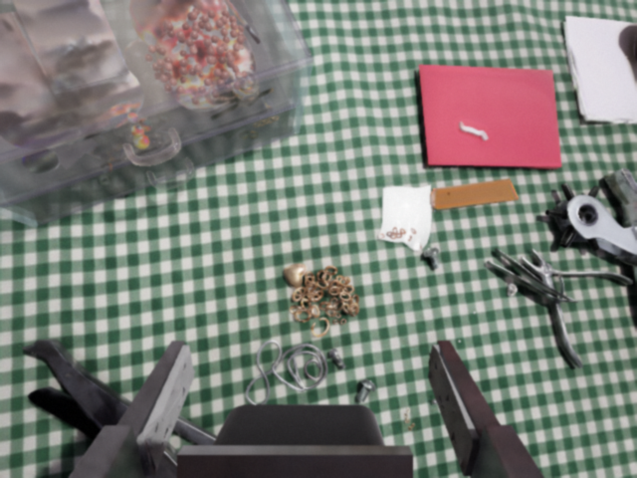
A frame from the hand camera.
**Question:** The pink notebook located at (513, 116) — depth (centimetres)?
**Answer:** ~32.9 cm.

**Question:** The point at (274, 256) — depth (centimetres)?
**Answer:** ~28.6 cm.

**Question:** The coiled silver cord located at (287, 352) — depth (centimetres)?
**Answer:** ~27.2 cm.

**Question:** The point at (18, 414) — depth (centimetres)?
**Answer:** ~24.5 cm.

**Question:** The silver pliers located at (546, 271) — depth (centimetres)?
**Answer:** ~30.8 cm.

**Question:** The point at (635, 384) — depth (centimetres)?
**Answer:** ~30.8 cm.

